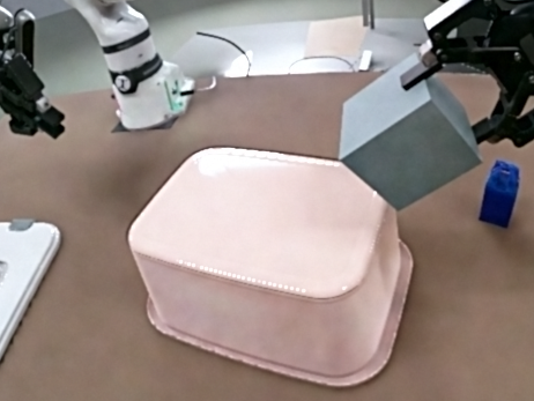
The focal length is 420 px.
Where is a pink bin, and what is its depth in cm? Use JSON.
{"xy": [269, 301], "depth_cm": 38.0}
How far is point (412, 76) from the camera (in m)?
0.326
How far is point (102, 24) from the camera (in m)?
0.729
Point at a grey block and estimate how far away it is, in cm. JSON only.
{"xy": [380, 132], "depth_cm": 32.0}
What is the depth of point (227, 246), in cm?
41.0
